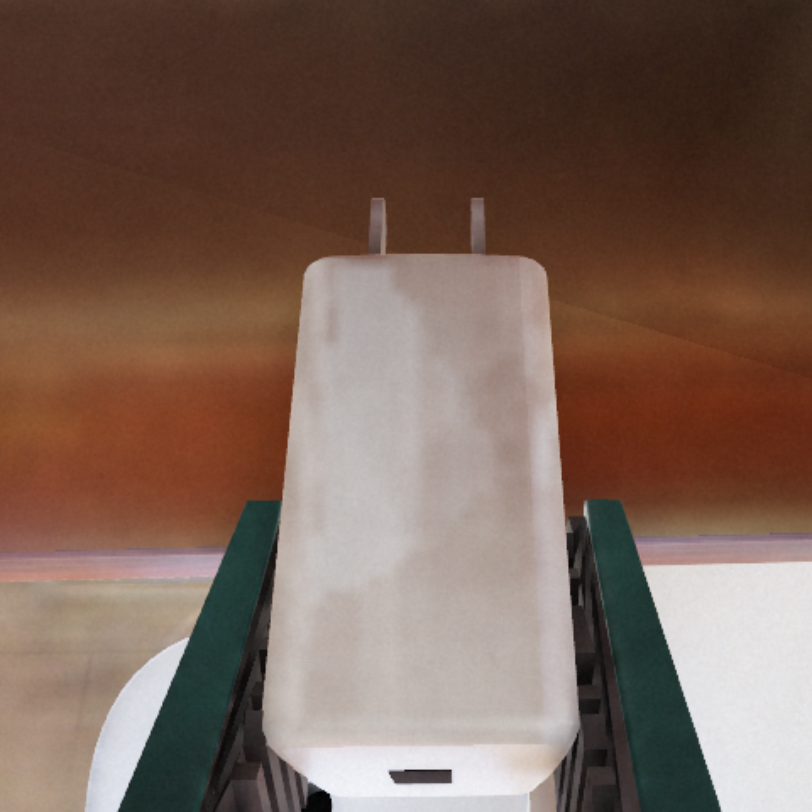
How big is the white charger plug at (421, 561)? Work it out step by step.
Physical size ≈ 6.0 cm
Opposite edges: (421, 253), (421, 796)
Apparent size = 796 − 253 = 543 px
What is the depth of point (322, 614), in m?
0.076
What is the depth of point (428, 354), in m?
0.089
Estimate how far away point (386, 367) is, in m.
0.088
